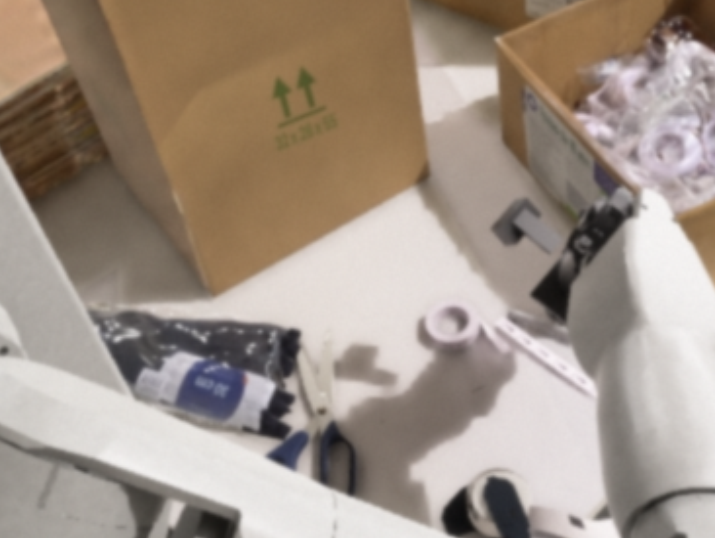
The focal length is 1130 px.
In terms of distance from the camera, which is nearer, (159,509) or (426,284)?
(159,509)

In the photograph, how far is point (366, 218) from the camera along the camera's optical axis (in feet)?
4.758

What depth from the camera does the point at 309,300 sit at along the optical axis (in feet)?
4.514

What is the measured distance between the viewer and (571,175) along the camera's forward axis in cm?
132.9

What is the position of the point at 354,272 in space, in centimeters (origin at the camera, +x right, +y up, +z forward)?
(-0.4, -0.5, 139.3)

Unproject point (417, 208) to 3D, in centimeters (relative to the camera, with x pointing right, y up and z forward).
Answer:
(7.6, 7.7, 144.7)

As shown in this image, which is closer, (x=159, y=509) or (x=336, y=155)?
(x=159, y=509)

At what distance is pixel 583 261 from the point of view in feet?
3.368

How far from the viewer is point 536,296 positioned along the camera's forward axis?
43.58 inches

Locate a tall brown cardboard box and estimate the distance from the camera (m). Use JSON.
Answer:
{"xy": [270, 134], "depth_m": 1.284}

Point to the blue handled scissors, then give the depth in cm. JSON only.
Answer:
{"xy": [323, 390], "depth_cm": 127.7}

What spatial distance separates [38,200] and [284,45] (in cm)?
52.6

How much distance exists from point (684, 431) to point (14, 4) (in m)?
1.165

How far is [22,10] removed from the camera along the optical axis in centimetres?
155.6

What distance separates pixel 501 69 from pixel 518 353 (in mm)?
357

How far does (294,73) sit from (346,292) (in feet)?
0.916

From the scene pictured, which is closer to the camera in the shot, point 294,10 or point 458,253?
point 294,10

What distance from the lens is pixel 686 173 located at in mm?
1294

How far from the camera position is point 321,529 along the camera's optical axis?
0.545 metres
